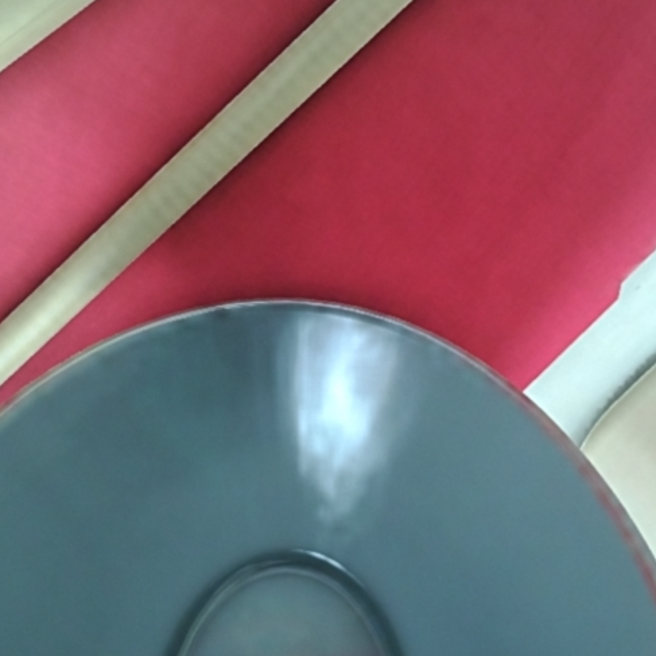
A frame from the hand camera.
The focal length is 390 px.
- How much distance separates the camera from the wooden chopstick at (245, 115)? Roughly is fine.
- about 5 cm
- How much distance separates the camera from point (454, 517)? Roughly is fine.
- about 7 cm
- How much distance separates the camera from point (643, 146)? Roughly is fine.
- about 8 cm
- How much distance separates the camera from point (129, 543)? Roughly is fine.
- about 8 cm
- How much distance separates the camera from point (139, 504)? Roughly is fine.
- about 8 cm
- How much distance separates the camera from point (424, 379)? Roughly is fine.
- about 7 cm
